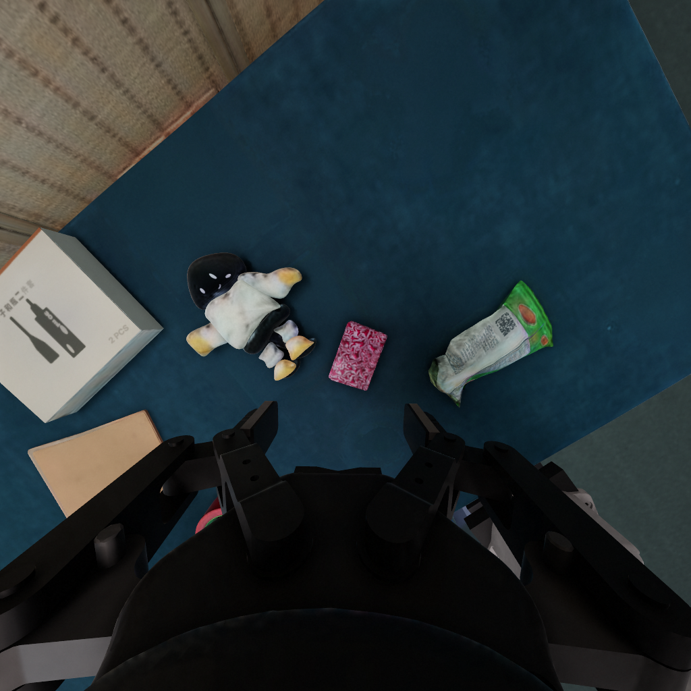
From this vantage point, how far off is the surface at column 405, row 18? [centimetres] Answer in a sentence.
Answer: Measured from the camera, the surface at column 405, row 18 is 27.6 centimetres away.
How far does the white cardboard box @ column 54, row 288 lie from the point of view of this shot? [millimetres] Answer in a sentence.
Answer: Along the camera's viewing axis, the white cardboard box @ column 54, row 288 is 287 millimetres out.
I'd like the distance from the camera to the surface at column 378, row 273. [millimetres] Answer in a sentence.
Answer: The surface at column 378, row 273 has a depth from the camera of 319 millimetres.
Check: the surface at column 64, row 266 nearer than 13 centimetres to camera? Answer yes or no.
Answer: No.
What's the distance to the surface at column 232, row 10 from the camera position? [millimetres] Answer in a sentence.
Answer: In camera coordinates, the surface at column 232, row 10 has a depth of 348 millimetres.
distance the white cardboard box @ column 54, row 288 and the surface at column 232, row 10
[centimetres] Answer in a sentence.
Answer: The surface at column 232, row 10 lies at a distance from the white cardboard box @ column 54, row 288 of about 49.7 centimetres.
